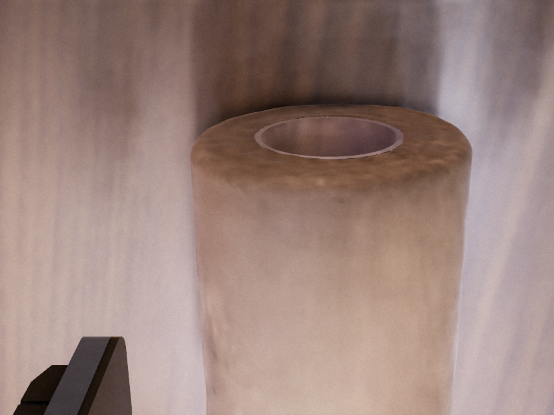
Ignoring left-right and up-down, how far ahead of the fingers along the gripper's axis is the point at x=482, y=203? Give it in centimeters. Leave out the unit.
6.2
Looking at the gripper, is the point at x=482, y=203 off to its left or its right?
right
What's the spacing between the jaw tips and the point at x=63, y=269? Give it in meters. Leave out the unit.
0.094
